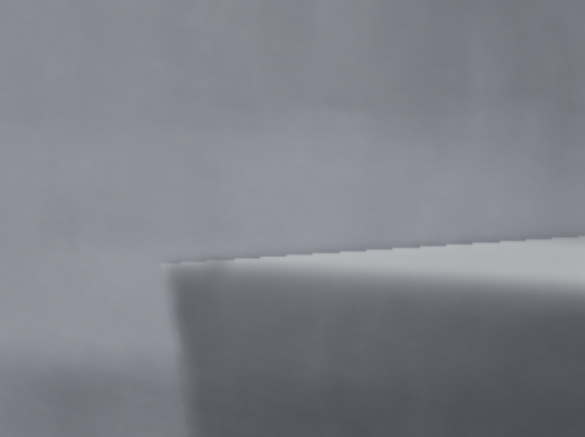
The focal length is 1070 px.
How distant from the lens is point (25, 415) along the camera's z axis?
145 mm

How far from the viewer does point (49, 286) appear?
0.137 metres

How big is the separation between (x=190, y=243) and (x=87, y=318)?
0.017 metres

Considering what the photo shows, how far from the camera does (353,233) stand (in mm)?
129

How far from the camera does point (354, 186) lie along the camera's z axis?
0.127 meters

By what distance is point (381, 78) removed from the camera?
0.121 meters

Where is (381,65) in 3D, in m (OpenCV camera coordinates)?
(0.010, -0.017, 0.120)

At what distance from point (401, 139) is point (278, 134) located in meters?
0.014

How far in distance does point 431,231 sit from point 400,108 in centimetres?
1.6

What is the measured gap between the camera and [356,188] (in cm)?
12.7

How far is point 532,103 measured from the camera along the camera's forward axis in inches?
4.73

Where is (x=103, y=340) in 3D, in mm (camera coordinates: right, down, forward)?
(-24, 16, 139)

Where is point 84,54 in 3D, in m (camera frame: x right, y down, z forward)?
(-0.024, -0.019, 0.124)

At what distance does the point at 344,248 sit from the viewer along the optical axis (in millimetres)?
130

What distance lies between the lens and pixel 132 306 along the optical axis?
0.137 meters
